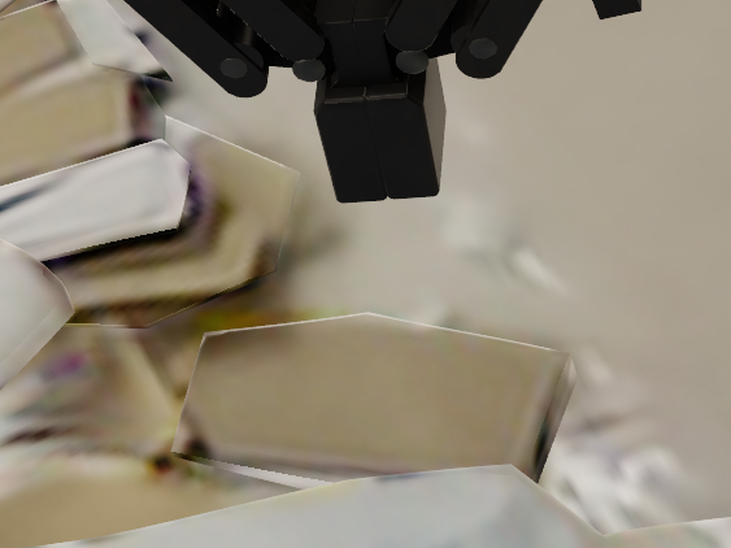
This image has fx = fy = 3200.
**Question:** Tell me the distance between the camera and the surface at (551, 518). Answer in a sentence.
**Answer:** The distance from the camera to the surface at (551, 518) is 49.5 cm.

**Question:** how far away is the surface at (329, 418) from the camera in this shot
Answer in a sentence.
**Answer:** The surface at (329, 418) has a depth from the camera of 55.6 cm.

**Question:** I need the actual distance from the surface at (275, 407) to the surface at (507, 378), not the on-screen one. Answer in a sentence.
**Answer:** As the crow flies, the surface at (275, 407) to the surface at (507, 378) is 4.2 cm.

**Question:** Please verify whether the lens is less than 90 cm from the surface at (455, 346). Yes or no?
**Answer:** Yes.

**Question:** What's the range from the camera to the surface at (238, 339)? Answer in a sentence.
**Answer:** The depth of the surface at (238, 339) is 57.5 cm.

